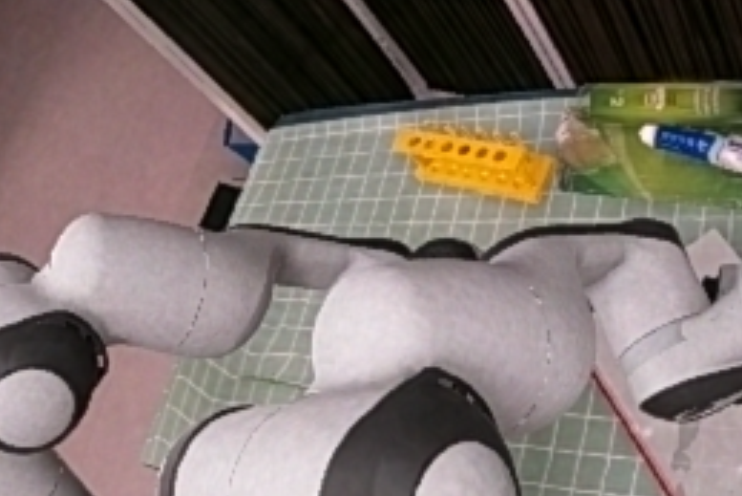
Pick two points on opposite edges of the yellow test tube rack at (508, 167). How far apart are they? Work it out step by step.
True size ≈ 24.7 cm
Edge pixels: (395, 141), (552, 173)
Size in the image = √((552 − 395)² + (173 − 141)²) = 160 px
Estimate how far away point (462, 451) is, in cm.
33.3
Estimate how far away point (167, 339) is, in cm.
65.7
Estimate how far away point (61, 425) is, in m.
0.572
